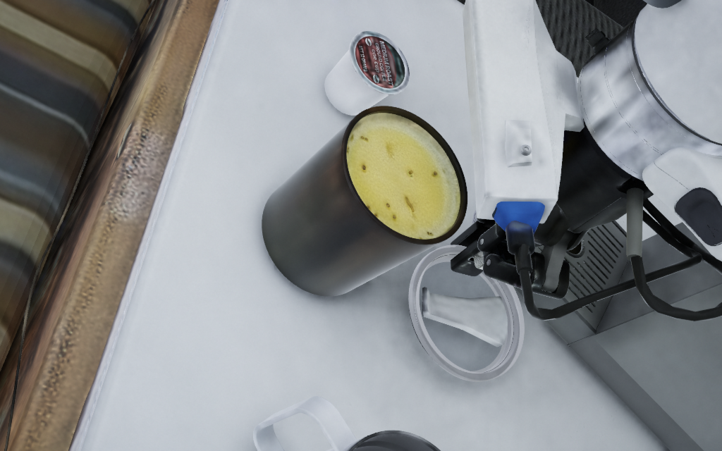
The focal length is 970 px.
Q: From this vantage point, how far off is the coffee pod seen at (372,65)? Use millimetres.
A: Its depth is about 662 millimeters.
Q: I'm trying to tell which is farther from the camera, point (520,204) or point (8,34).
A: It's point (8,34).
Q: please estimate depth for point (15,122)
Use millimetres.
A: About 605 millimeters.
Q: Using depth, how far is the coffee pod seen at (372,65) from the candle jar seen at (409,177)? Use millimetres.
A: 125 millimeters or so.
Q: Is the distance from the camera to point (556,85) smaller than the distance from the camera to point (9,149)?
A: Yes
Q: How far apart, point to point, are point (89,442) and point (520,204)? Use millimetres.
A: Around 252 millimeters.
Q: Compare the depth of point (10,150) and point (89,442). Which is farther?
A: Point (10,150).
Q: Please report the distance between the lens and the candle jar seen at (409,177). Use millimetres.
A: 569 millimeters, roughly.
